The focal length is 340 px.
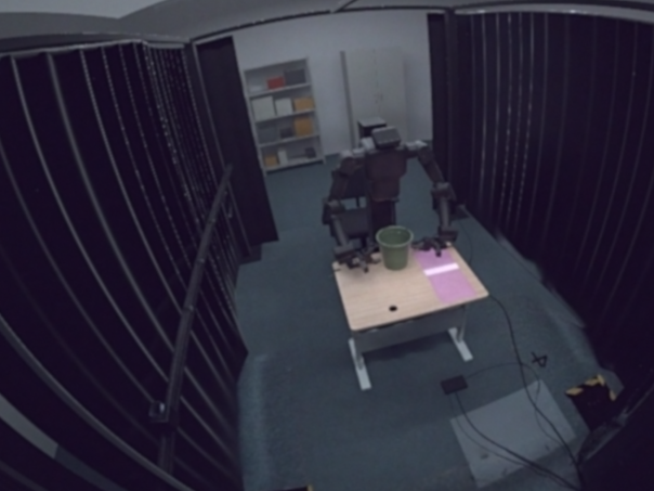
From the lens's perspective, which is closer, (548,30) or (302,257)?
(548,30)

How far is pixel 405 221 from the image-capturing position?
366.4 centimetres

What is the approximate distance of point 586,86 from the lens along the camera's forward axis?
1.556 meters

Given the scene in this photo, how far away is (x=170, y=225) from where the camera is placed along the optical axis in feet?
5.234

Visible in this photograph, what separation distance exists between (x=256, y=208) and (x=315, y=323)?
144.5 centimetres

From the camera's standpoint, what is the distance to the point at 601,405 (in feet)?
4.902

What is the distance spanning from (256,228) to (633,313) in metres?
3.434

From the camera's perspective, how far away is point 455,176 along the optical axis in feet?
11.098

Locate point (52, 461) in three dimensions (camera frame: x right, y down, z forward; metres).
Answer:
(-0.610, 0.448, 0.458)

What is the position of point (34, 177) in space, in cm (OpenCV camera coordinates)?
(-76.8, -19.0, 64.6)

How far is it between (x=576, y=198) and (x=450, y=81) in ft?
5.358

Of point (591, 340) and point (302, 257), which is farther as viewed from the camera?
point (302, 257)

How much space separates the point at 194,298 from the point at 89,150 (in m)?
0.787

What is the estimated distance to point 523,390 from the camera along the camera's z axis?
1.779m

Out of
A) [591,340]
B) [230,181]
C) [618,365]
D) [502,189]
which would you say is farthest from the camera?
[230,181]

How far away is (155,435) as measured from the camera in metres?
1.030

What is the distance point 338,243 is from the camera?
6.490ft
